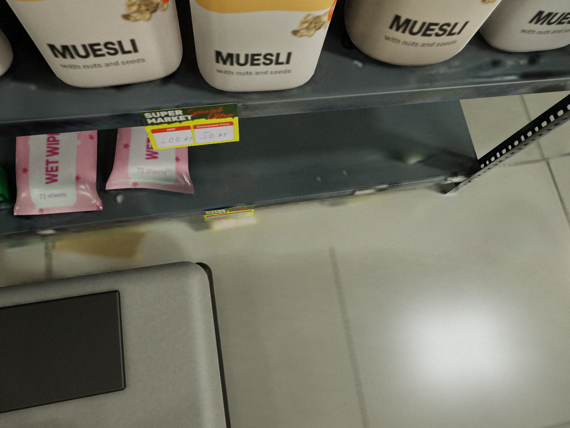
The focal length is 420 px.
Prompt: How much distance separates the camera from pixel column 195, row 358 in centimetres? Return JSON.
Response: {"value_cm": 66.0}

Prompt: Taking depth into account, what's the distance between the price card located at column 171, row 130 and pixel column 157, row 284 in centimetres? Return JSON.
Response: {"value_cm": 30.4}

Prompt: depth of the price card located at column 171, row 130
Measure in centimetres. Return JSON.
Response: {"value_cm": 47.5}

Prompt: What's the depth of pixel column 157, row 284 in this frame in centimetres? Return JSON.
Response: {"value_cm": 68.3}

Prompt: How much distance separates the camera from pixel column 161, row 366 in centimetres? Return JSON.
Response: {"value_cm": 65.0}

